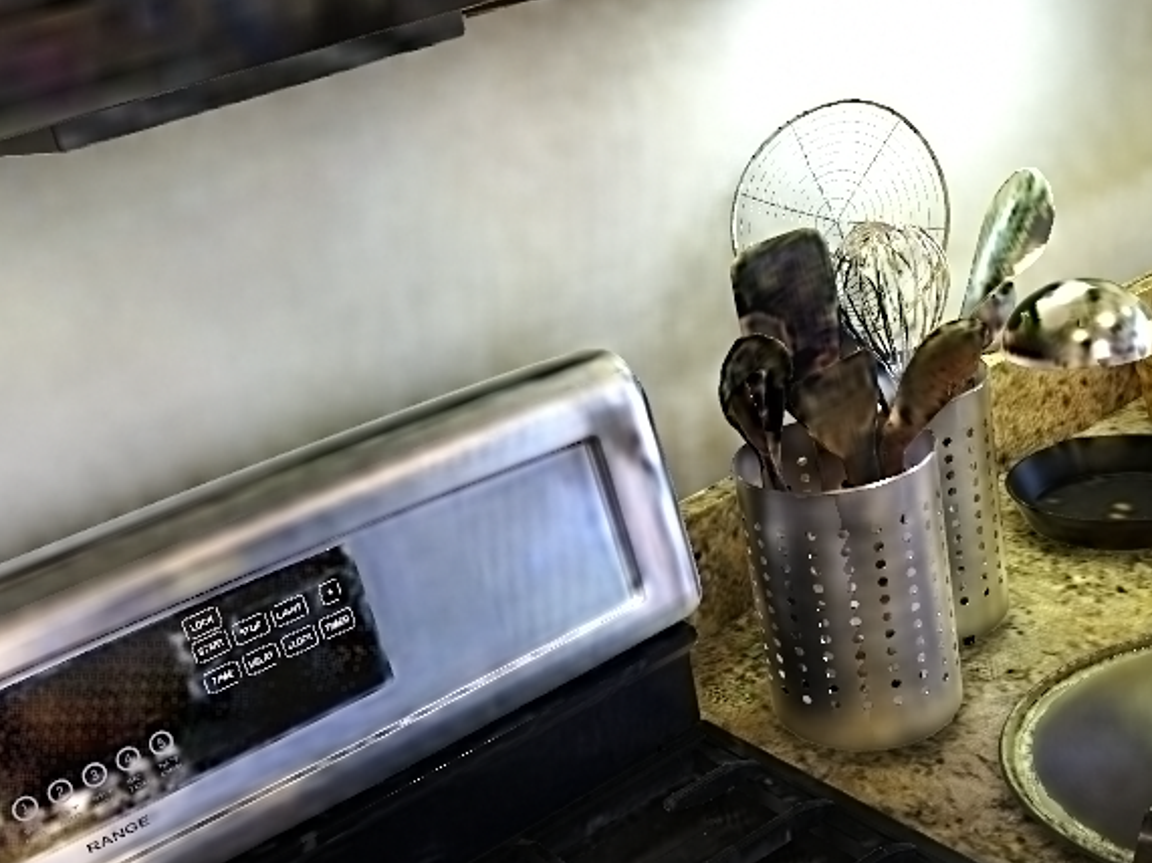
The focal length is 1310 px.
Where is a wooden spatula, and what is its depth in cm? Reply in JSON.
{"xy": [828, 404], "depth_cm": 79.6}
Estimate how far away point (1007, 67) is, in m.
1.061
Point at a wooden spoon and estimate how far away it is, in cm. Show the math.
Location: (927, 376)
Edge pixels: (877, 453), (976, 318)
Apparent size = √((976 − 877)² + (453 − 318)²) = 167 px
Real size ≈ 10.1 cm
Depth = focal length × real size ÷ apparent size = 1310 × 10.1 ÷ 167 = 79.2 cm
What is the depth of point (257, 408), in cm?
81.4
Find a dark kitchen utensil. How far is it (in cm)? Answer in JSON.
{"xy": [745, 394], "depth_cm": 77.3}
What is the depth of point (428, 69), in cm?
82.0
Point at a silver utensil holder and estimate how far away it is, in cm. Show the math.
Location: (916, 581)
Edge pixels: (754, 594), (950, 574)
Apparent size = √((950 − 754)² + (594 − 574)²) = 197 px
Real size ≈ 11.6 cm
Depth = focal length × real size ÷ apparent size = 1310 × 11.6 ÷ 197 = 77.1 cm
